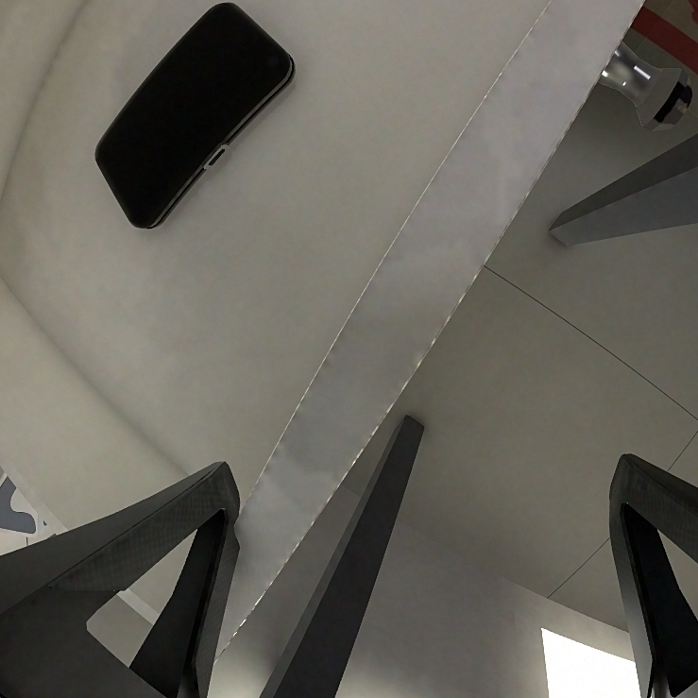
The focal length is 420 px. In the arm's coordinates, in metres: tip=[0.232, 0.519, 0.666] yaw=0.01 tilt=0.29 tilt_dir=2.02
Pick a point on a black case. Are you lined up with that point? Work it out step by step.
Black case: at (147, 137)
Where the gripper would land: (466, 294)
Error right in the image ~ -0.131 m
Error up in the image ~ 0.120 m
Image right, in the arm's axes = (cos(yaw), sin(yaw)) = (cos(0.01), sin(0.01)) = (1.000, 0.010)
Image up, in the arm's axes = (-sin(yaw), cos(yaw)) = (-0.010, 1.000)
Move = error right * image right + error up * image up = -0.131 * (1.000, 0.010) + 0.120 * (-0.010, 1.000) = (-0.132, 0.119) m
New position = tip + move = (0.232, 0.519) + (-0.132, 0.119) = (0.100, 0.638) m
Distance to move = sqrt((-0.132)**2 + 0.119**2) = 0.178 m
Lined up (within 0.02 m)? 0.178 >= 0.02, so no
